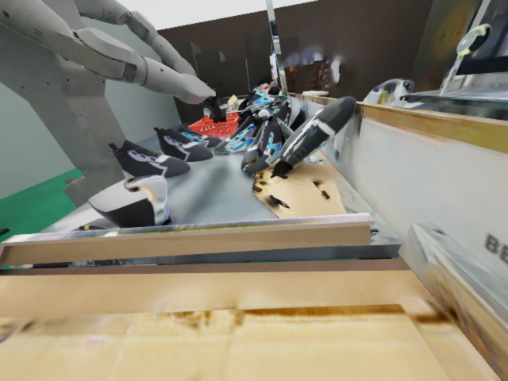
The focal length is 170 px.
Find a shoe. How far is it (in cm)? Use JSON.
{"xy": [319, 128], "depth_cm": 39.6}
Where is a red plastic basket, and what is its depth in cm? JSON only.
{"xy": [232, 126], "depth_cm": 99.9}
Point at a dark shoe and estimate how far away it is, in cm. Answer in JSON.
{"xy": [258, 149], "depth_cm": 52.9}
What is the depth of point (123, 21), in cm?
95.2
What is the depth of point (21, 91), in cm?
59.4
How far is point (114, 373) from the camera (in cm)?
15.0
